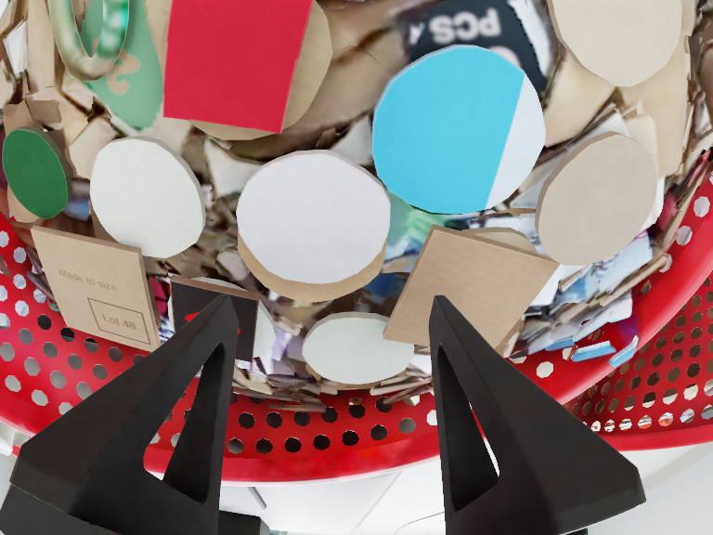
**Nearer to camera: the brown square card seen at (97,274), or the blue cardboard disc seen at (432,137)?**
blue cardboard disc

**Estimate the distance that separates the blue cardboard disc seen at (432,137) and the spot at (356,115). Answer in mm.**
28

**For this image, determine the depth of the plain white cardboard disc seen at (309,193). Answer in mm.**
113

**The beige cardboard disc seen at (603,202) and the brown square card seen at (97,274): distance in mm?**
220

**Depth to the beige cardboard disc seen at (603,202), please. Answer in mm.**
105

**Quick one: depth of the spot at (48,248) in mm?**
129

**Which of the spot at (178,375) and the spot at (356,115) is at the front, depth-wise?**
spot at (178,375)

